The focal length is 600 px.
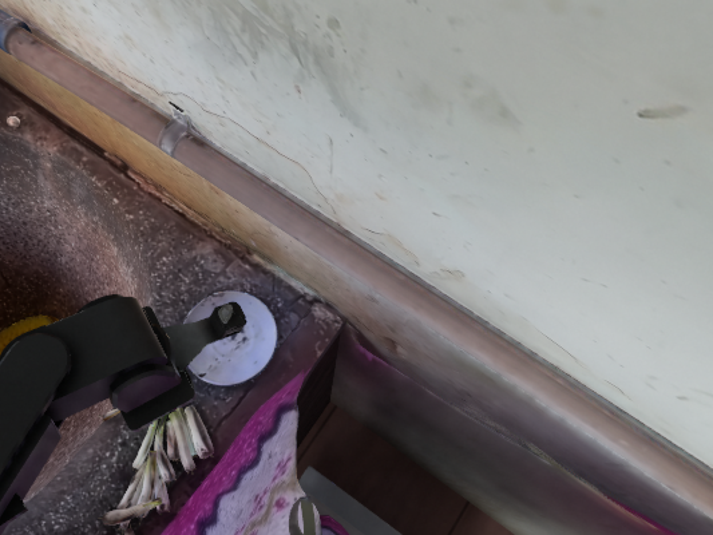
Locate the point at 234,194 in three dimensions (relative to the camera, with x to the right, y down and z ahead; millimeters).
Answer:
(-97, -58, 471)

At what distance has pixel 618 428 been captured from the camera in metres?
0.42

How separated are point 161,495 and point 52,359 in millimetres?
252

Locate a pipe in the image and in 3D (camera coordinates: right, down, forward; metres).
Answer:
(443,316), at (0.063, 0.036, 0.439)

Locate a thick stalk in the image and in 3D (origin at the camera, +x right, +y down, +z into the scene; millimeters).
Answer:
(208, 448), at (-155, 189, 620)

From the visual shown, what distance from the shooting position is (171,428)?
63.2 centimetres

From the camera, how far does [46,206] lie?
815 millimetres

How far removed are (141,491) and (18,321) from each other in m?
0.40

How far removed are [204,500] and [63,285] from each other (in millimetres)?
461

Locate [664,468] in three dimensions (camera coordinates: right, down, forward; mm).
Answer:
(208, 136, 411)

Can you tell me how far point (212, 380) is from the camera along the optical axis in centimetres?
64.2

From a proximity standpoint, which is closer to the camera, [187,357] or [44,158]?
[187,357]

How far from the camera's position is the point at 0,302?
0.89m

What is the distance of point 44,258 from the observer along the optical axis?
2.869ft

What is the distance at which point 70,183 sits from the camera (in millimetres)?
762

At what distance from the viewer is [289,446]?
523 mm

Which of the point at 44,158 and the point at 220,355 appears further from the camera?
the point at 44,158

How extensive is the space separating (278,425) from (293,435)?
1.68 inches
